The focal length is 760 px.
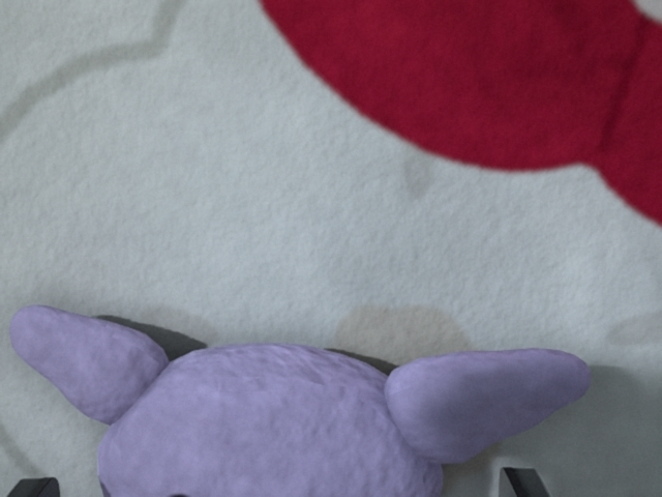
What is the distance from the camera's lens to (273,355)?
0.488 feet

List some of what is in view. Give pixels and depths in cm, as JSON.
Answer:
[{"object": "purple plush toy", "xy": [178, 432], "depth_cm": 14.3}]

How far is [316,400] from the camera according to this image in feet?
0.47

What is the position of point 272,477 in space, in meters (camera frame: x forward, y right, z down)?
(0.141, -0.011, 0.043)

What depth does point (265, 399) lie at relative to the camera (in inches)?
5.58

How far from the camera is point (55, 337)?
0.15m

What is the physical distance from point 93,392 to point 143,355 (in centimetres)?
1.2

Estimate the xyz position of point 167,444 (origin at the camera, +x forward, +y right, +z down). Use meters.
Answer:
(0.144, -0.031, 0.037)

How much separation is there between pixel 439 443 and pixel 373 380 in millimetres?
17

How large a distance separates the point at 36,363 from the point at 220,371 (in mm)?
38

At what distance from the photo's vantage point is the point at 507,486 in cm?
14.1

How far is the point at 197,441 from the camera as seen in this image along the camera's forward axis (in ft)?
0.46

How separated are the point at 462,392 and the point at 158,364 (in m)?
0.06

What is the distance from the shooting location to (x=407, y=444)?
0.15 metres

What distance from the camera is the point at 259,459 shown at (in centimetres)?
14.1
